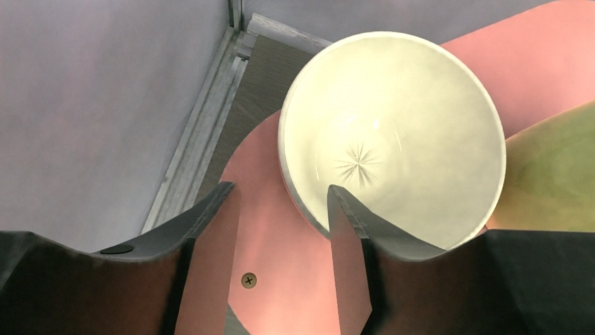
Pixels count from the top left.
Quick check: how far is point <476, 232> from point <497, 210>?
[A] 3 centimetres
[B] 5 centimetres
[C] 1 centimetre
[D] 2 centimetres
B
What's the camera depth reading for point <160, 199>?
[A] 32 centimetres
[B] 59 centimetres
B
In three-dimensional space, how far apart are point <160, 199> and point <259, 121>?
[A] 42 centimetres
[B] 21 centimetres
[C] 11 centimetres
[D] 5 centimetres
B
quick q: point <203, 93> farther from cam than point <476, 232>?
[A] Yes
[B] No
A
